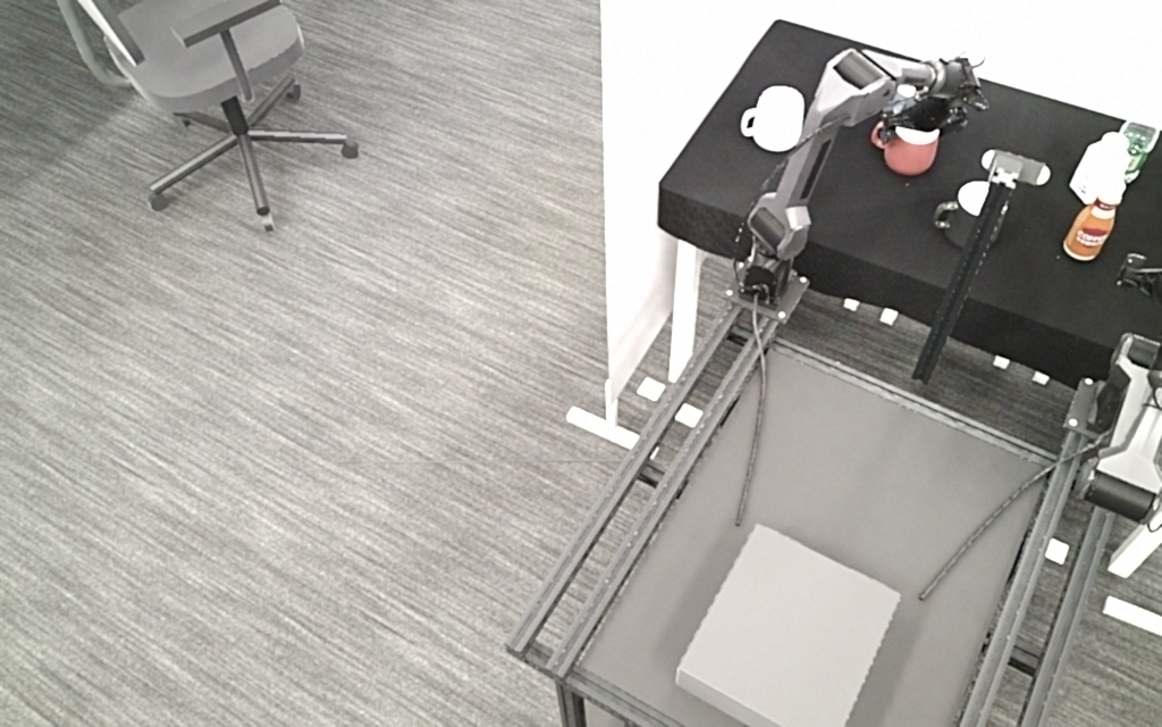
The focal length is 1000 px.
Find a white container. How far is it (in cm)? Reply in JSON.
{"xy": [1111, 160], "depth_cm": 182.0}
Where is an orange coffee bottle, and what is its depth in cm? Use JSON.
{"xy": [1100, 214], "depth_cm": 173.0}
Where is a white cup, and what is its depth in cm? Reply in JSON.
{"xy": [783, 111], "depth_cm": 203.5}
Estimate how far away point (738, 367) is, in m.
1.751
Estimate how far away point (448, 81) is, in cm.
334.1
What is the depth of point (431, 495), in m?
2.430
